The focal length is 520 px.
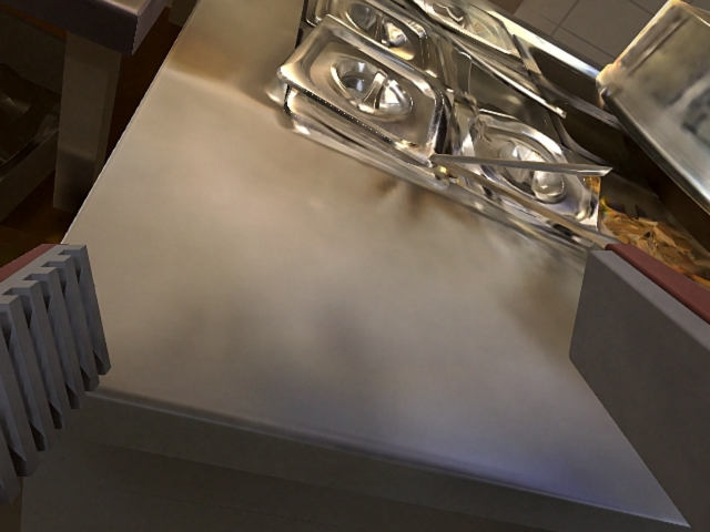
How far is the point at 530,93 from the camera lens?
68.9 centimetres

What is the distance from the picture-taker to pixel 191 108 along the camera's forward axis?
362mm

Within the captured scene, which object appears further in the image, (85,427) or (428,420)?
(428,420)

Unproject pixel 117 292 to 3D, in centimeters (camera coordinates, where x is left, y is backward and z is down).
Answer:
(11.3, -24.9, 1.2)

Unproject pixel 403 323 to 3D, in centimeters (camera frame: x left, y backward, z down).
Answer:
(-3.0, -32.3, 3.5)

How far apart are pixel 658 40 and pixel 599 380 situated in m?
0.735

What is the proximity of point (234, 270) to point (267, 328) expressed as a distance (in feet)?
0.129

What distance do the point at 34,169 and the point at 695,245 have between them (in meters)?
0.781

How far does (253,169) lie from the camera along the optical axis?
0.351 meters

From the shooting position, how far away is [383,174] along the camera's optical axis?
0.419m

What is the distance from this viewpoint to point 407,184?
42.6 centimetres

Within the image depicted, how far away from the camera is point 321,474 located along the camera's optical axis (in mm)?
271

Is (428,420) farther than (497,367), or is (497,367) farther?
(497,367)

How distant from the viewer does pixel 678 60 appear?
1.978 feet

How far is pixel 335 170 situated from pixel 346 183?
1.4cm

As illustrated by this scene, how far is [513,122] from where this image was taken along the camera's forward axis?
1.941 ft

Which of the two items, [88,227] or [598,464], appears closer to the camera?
[88,227]
